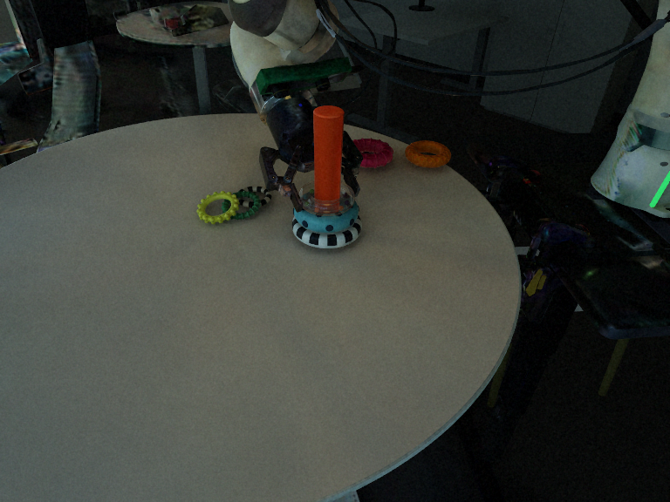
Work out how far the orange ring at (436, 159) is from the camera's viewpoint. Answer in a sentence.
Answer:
Along the camera's viewing axis, the orange ring at (436, 159) is 0.912 meters out.
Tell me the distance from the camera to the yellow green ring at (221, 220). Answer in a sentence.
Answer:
The yellow green ring at (221, 220) appears at a camera distance of 0.748 meters.
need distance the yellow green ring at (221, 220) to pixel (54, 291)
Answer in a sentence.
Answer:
As the crow flies, the yellow green ring at (221, 220) to pixel (54, 291) is 0.244 meters.
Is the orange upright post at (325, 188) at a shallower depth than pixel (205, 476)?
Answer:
No
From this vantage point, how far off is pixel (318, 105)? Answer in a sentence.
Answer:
The camera sees pixel (318, 105) at a depth of 0.803 meters.
